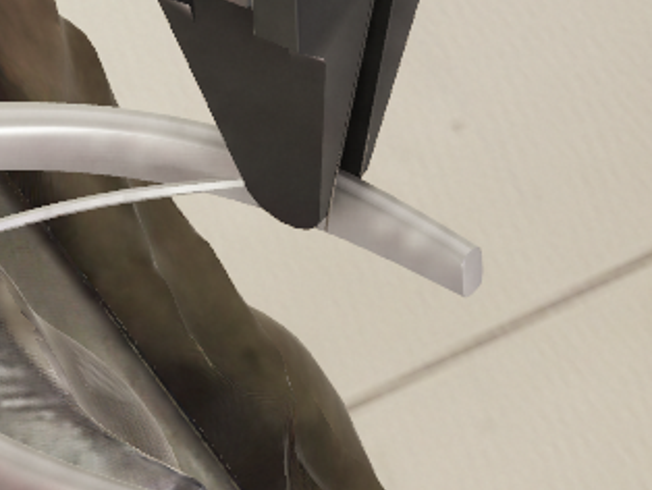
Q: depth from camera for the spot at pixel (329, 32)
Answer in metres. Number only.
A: 0.52
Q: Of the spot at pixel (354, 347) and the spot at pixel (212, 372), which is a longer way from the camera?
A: spot at pixel (354, 347)
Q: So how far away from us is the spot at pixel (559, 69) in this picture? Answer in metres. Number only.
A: 1.92
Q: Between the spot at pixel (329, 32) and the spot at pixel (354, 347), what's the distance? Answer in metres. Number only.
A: 1.32
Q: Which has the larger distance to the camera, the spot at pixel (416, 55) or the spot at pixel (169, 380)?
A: spot at pixel (416, 55)
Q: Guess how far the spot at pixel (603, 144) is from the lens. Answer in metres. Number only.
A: 1.90
